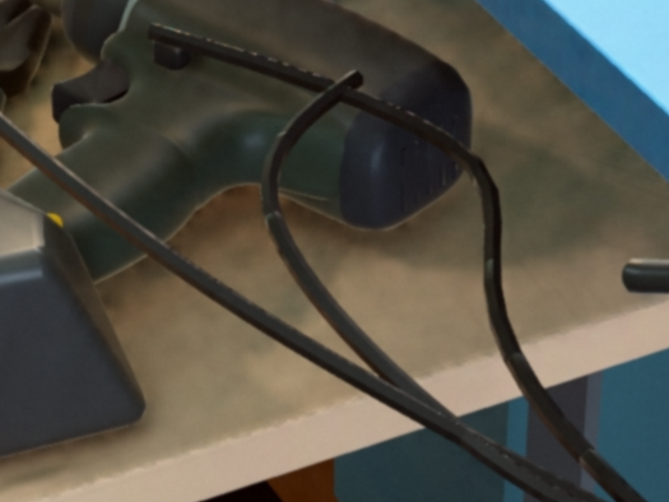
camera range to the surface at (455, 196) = 97.5 centimeters
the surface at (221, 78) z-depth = 94.9 centimeters
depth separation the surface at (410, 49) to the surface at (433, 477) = 40.1 centimeters
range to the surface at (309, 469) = 156.8 centimeters
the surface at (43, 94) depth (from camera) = 102.1 centimeters
